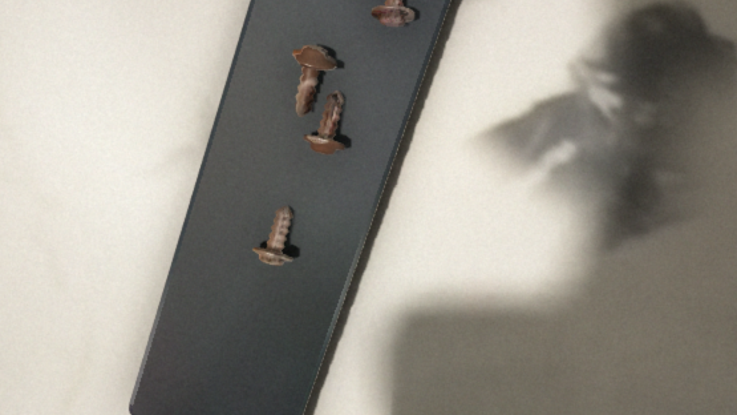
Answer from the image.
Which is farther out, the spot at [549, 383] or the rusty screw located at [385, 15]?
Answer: spot at [549, 383]
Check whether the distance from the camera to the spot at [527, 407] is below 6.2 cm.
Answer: nope
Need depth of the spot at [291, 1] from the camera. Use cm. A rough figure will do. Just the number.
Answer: 13
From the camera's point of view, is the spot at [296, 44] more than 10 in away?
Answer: nope
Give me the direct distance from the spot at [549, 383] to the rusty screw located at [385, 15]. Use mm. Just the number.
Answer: 81
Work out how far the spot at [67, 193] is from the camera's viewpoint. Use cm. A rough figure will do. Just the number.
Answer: 15
